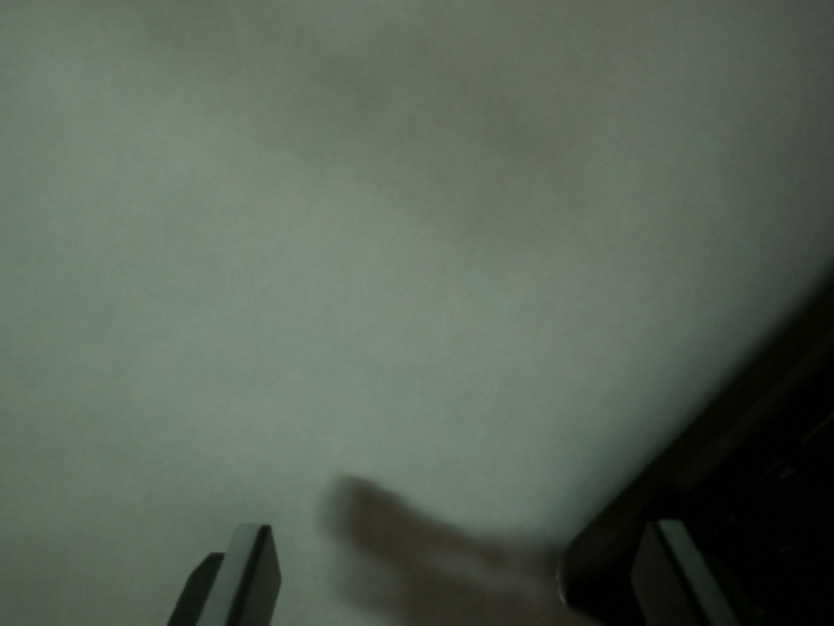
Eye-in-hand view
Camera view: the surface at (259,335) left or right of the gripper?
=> Left
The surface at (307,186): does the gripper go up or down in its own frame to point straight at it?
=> Up
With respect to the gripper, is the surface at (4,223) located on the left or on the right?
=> Left
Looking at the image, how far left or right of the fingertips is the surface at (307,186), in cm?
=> Left 3.3 cm
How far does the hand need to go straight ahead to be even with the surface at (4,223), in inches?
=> 0.4 in
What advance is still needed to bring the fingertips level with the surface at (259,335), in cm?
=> 1.4 cm
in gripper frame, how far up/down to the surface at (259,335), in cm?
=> Up 4.0 cm
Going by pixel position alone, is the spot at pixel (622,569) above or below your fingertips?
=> Below
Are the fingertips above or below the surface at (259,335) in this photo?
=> Below
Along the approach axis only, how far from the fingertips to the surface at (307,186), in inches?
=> 0.8 in
